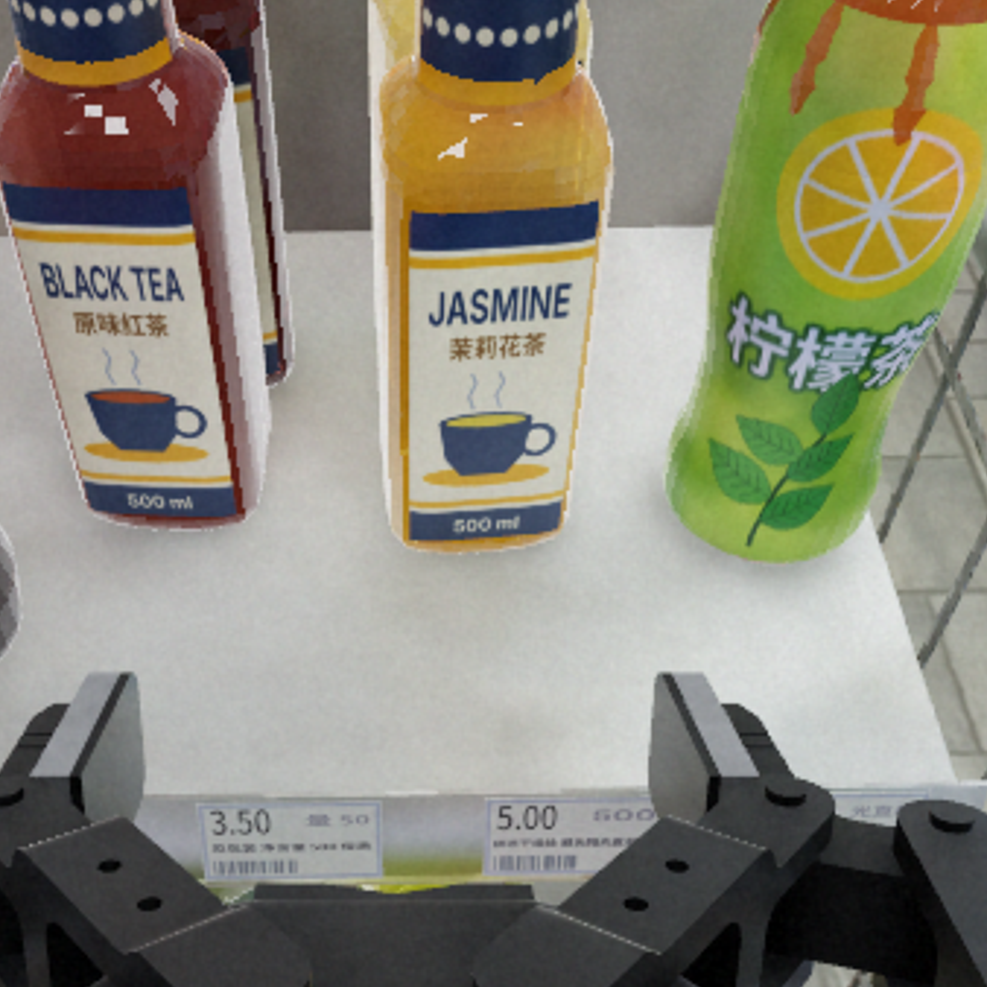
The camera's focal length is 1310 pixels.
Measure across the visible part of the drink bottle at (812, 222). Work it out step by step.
Physical size ≈ 6.2 cm
Endpoints: (721, 192), (960, 272)
Size in pixels = √((960 − 721)² + (272 − 192)²) = 252 px
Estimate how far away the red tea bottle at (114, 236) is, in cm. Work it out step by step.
Physical size ≈ 6.4 cm
Endpoints: (15, 249), (247, 220)
Size in pixels = √((247 − 15)² + (249 − 220)²) = 234 px
Depth = focal length × physical size ÷ size in pixels = 1310 × 6.4 ÷ 234 = 35.8 cm
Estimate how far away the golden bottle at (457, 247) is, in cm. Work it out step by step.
Physical size ≈ 5.7 cm
Endpoints: (376, 249), (603, 244)
Size in pixels = √((603 − 376)² + (249 − 244)²) = 227 px
Depth = focal length × physical size ÷ size in pixels = 1310 × 5.7 ÷ 227 = 32.9 cm
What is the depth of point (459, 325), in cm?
33.3
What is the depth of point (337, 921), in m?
0.138
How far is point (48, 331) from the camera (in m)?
0.351
